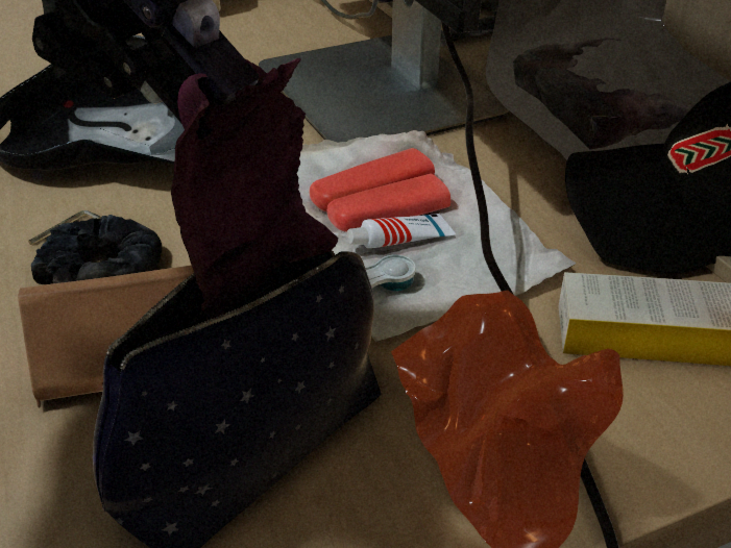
which is deeper the navy pouch seen at (227, 418) or the orange bag seen at (463, 365)
The orange bag.

Camera distance of the surface at (81, 385) in centimeters?
49.0 cm.

Check whether the distance from the camera to the small box seen at (679, 320) is below 86 cm.
Yes.

What depth would a depth sensor at the camera report for the surface at (209, 178) in centimeters?
35.7 cm.

